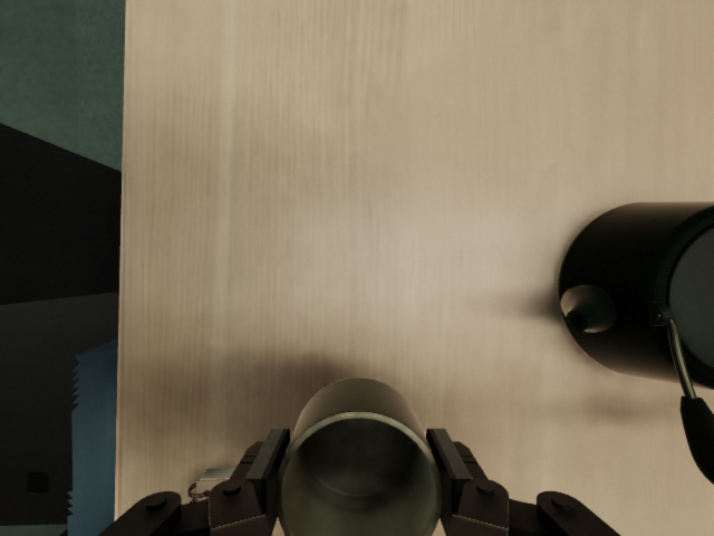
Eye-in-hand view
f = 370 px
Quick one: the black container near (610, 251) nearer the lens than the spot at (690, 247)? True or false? false
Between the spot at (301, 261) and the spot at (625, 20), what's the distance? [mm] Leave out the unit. 228
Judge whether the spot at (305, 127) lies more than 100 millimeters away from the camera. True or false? true
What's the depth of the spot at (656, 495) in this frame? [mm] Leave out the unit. 209
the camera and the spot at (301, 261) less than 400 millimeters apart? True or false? true
